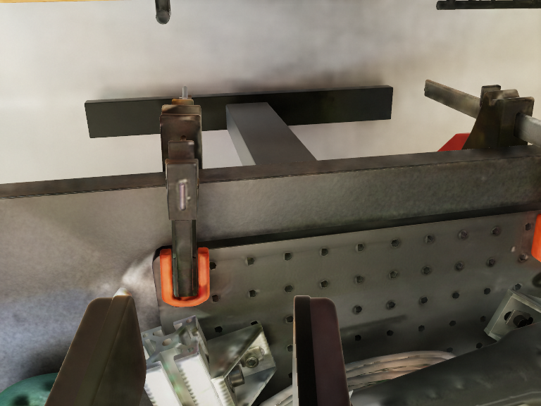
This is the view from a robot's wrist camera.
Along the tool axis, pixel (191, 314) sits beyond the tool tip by 18 cm.
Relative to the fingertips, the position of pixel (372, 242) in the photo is higher.
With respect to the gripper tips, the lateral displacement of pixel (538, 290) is 22 cm to the right.
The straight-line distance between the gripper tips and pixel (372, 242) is 26 cm.
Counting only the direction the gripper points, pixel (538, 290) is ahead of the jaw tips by 22 cm.
